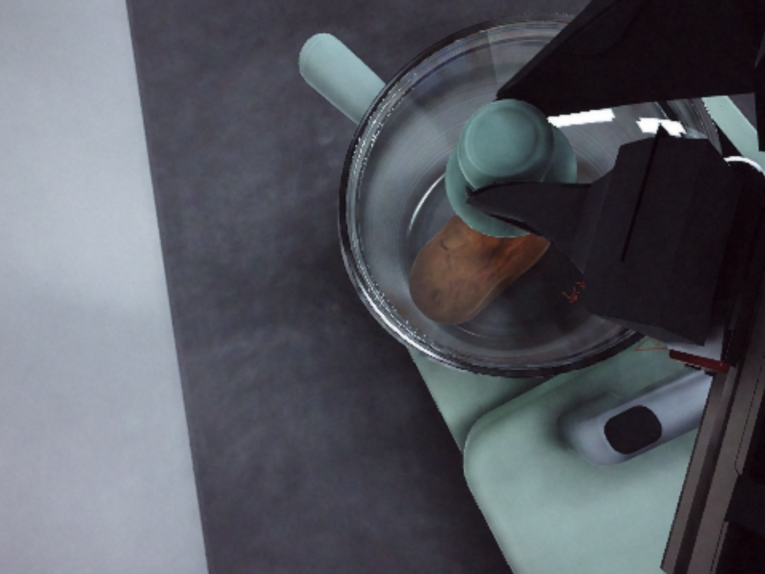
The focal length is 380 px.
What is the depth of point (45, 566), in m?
0.240
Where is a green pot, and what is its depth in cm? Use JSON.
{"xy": [357, 93], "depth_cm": 21.9}
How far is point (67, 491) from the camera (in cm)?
26.2
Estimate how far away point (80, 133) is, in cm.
34.6
